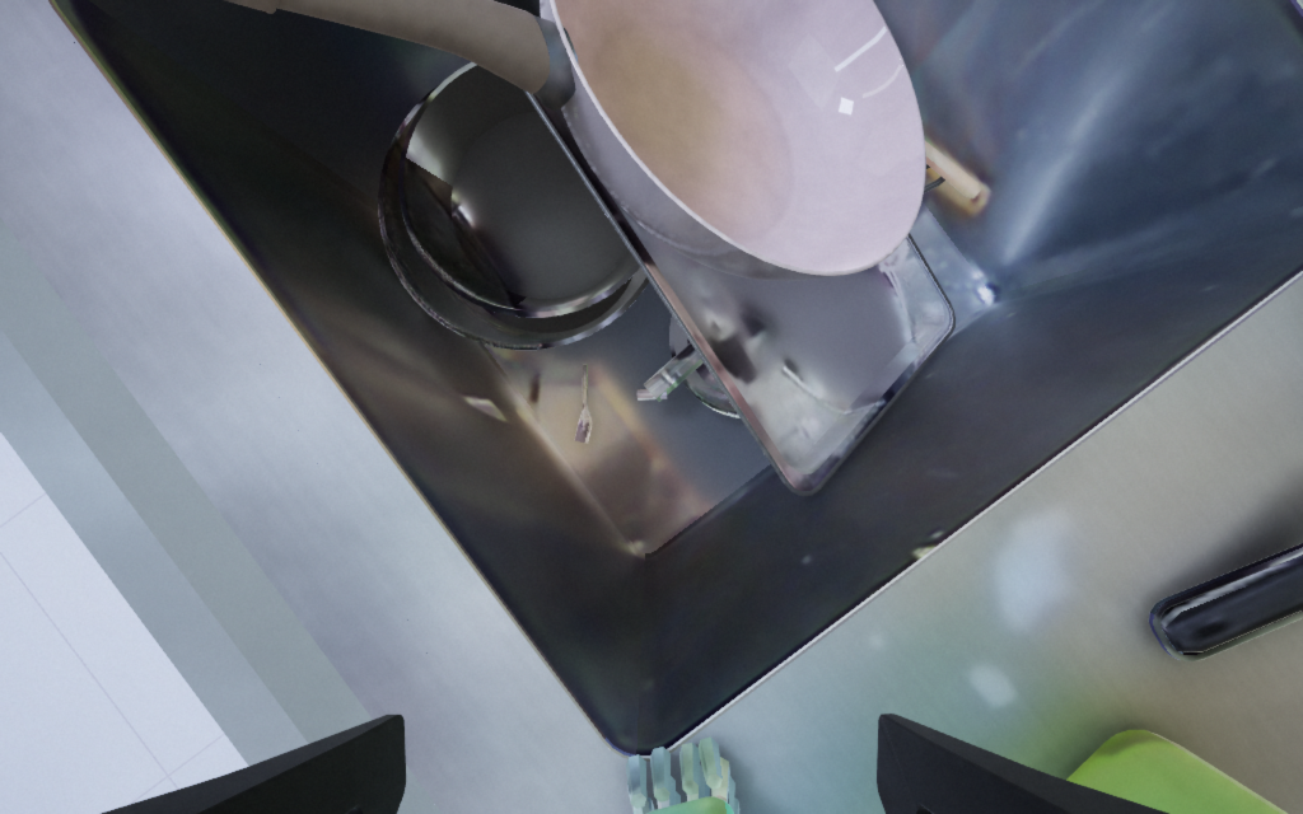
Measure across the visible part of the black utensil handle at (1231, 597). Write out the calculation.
Physical size ≈ 2.9 cm
Endpoints: (1222, 574), (1248, 640)
Apparent size = √((1248 − 1222)² + (640 − 574)²) = 71 px
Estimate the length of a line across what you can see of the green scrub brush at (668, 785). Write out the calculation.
Physical size ≈ 4.5 cm
Endpoints: (628, 793), (730, 774)
Apparent size = √((730 − 628)² + (793 − 774)²) = 104 px
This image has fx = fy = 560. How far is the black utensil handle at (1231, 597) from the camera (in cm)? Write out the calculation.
Depth = focal length × physical size ÷ apparent size = 560 × 2.9 ÷ 71 = 22.9 cm
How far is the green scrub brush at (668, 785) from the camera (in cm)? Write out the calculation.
Depth = focal length × physical size ÷ apparent size = 560 × 4.5 ÷ 104 = 24.2 cm
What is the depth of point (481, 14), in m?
0.252
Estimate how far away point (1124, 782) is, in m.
0.230
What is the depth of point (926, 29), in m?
0.425
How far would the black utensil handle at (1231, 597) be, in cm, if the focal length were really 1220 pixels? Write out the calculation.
Depth = focal length × physical size ÷ apparent size = 1220 × 2.9 ÷ 71 = 49.8 cm
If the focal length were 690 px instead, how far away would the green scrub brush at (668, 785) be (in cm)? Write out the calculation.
Depth = focal length × physical size ÷ apparent size = 690 × 4.5 ÷ 104 = 29.9 cm
